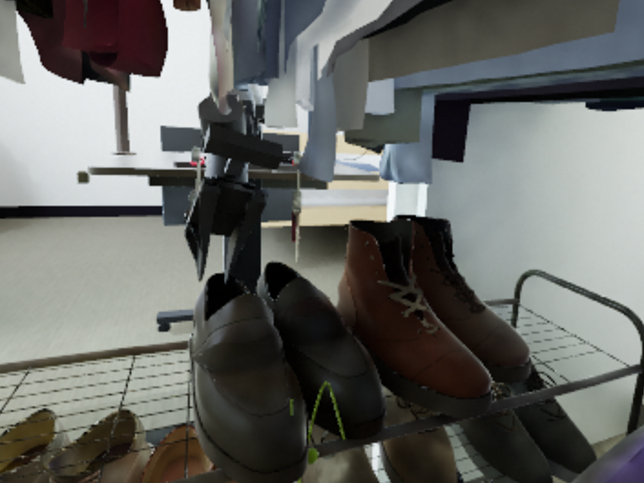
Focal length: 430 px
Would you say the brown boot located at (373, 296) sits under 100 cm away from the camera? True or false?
True.
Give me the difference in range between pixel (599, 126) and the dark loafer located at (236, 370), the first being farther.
37.6 cm.
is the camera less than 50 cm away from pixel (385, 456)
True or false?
False.
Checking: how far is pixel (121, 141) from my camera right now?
129.9 cm.
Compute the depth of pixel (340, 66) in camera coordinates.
53.5 cm.
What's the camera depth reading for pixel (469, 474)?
99.4 cm.
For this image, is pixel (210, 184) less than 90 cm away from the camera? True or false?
True.
